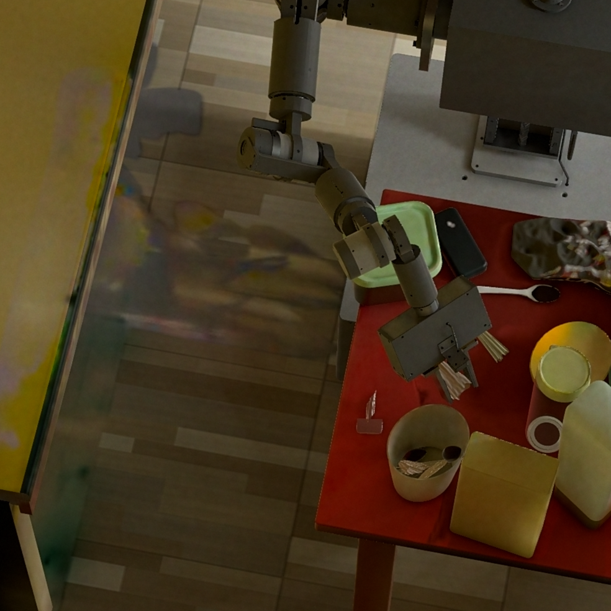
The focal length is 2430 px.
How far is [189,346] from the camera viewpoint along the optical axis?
4718 mm

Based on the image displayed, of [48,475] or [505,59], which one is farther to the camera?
[48,475]

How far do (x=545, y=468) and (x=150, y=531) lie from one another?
1277mm

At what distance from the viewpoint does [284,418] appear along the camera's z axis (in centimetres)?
465.4

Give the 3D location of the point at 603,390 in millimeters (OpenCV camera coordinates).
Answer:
(420, 121, 3437)

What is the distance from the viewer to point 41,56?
415.9 cm

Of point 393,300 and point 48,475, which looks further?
point 48,475

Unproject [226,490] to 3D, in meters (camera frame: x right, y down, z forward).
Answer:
(-0.148, 0.348, 4.589)

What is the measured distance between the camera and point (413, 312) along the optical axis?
360.2 centimetres

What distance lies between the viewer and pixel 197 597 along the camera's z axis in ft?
14.752

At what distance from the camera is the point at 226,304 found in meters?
4.758

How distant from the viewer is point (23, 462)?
3836 mm

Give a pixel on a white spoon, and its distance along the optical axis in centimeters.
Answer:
[548, 291], 386.3 centimeters

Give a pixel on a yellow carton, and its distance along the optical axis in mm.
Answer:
(497, 469), 3456 mm

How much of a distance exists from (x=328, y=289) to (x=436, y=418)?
113.0cm

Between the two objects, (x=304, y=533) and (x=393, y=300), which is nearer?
(x=393, y=300)

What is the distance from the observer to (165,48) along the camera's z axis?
5011 millimetres

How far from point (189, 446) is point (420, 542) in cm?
102.1

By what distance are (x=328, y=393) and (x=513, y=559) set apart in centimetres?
105.6
